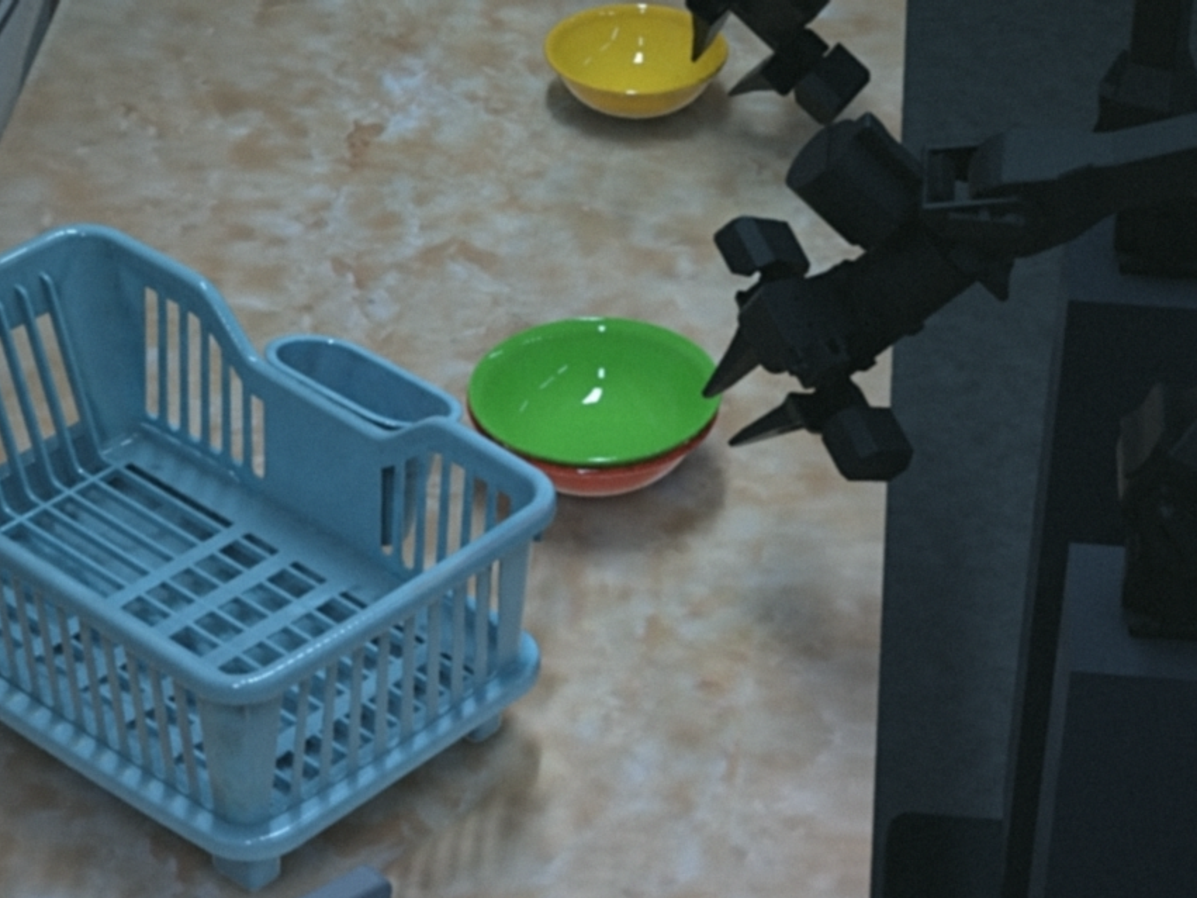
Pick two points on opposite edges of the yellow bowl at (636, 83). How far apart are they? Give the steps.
Physical size ≈ 14.2 cm
Opposite edges: (547, 61), (727, 61)
Size in pixels = 727 - 547 = 180 px
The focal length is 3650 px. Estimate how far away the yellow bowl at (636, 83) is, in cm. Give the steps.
Distance from the camera = focal length * physical size / size in pixels = 3650 * 14.2 / 180 = 287.9 cm
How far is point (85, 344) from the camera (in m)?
2.403
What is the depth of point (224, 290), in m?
2.689
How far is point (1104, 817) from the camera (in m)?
2.421
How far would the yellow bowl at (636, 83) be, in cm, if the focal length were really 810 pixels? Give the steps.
Distance from the camera = focal length * physical size / size in pixels = 810 * 14.2 / 180 = 63.9 cm
